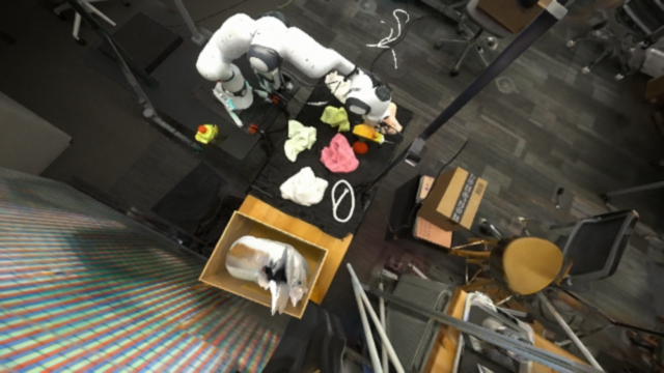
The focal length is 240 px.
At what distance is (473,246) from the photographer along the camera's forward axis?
2197 mm

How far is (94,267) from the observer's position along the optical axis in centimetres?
95.8

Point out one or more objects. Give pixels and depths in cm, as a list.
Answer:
- metal rail (555, 362): 63.7 cm
- mesh chair (588, 236): 143.6 cm
- white cloth (296, 191): 121.0 cm
- stool (524, 271): 140.1 cm
- pink cloth (339, 155): 128.5 cm

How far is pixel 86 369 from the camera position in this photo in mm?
538

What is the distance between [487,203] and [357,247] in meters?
1.337

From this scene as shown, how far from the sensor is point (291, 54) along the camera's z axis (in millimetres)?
818

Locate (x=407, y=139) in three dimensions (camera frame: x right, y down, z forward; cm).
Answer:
(75.6, -47.5, 241.2)

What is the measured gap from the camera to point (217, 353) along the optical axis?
0.818 m

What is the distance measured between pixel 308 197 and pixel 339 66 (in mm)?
620

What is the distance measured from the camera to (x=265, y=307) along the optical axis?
1.482 meters

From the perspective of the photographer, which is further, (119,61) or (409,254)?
(409,254)

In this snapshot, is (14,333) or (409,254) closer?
(14,333)

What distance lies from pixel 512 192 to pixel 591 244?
1043 mm

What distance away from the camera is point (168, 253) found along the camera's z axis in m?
1.560

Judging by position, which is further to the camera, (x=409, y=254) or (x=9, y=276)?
(x=409, y=254)

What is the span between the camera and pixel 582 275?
1310 millimetres

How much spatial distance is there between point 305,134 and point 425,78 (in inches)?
78.27

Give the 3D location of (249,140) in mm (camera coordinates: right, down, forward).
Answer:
(-473, -265, 1377)
